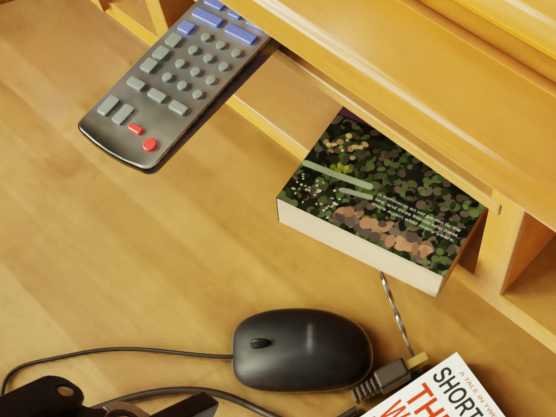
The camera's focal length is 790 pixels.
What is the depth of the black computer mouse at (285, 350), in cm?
57.6
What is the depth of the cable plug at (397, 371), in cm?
54.1
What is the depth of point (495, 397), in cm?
55.8
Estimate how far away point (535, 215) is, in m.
0.23
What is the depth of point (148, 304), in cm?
61.2
